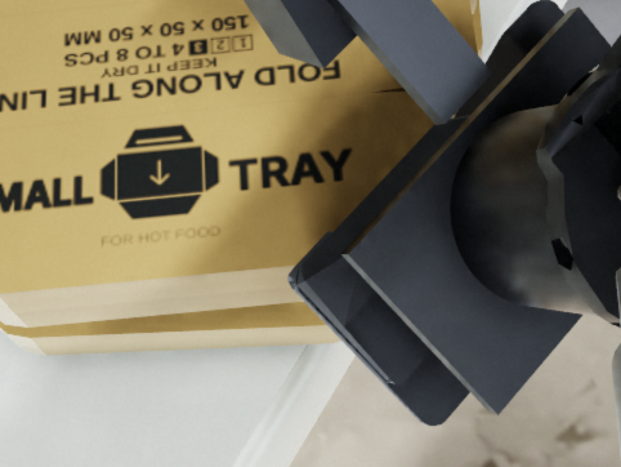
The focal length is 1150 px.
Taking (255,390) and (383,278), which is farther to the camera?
(255,390)

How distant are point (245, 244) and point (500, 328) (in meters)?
0.110

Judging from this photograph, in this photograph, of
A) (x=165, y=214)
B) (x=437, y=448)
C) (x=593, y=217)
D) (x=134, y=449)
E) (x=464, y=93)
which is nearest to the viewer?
(x=593, y=217)

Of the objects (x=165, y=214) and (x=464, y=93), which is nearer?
(x=464, y=93)

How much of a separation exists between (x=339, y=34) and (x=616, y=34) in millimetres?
1136

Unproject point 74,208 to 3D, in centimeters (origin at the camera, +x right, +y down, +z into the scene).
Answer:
(-8.5, -0.9, 41.3)

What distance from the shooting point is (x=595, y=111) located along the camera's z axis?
0.255 m

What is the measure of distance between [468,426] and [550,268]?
94.4 cm

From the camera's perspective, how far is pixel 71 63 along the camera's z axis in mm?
438

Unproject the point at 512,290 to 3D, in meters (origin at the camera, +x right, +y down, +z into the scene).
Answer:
(0.055, 0.016, 0.311)

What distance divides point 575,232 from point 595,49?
96 millimetres

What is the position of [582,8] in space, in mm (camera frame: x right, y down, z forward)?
(331, -273, 1383)

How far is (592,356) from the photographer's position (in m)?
1.214

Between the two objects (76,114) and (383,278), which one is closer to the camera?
(383,278)

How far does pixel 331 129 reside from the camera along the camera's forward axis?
16.43 inches

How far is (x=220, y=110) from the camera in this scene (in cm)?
42.4

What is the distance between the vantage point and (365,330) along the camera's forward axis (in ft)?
1.108

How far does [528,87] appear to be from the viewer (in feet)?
1.079

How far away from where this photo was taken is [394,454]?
119.1 cm

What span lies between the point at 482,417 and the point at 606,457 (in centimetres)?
13.1

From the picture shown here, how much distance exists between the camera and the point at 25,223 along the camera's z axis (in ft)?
1.354

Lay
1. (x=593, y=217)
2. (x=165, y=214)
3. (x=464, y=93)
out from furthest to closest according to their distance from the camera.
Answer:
(x=165, y=214)
(x=464, y=93)
(x=593, y=217)

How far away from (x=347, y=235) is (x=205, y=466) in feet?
0.504
